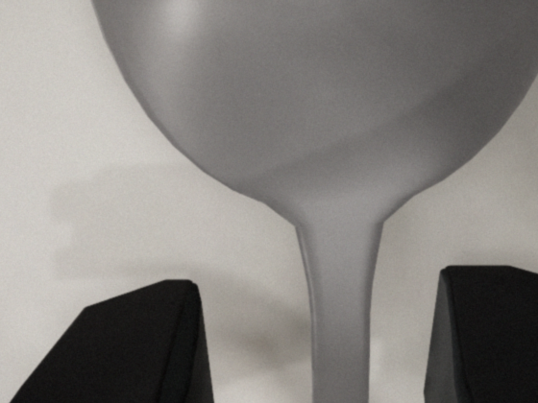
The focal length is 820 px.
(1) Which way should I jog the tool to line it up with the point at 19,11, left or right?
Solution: left
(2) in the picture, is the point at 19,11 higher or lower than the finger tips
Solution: higher
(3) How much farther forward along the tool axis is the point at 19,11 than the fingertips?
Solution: 0.5 cm
